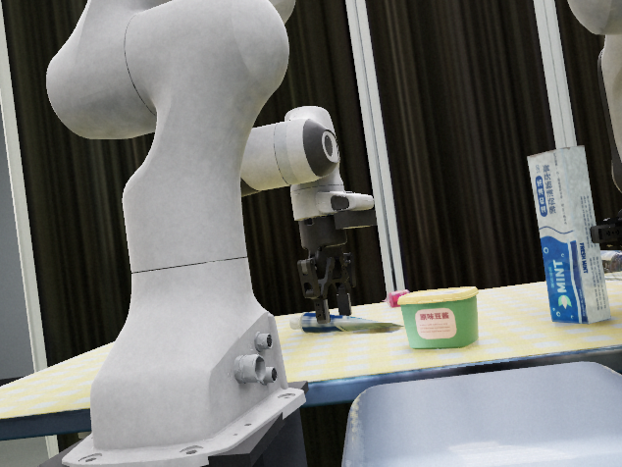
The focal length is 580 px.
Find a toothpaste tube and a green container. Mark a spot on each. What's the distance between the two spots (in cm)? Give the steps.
Toothpaste tube: pixel (339, 321), depth ≈ 93.2 cm
Green container: pixel (438, 311), depth ≈ 69.3 cm
Gap across the image ≈ 11.5 cm
Depth gap = 93.2 - 69.3 = 23.9 cm
Distance = √(gap across the image² + depth gap²) = √(11.5² + 23.9²) = 26.5 cm
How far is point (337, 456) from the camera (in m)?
1.79
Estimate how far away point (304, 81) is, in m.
1.82
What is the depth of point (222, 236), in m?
0.53
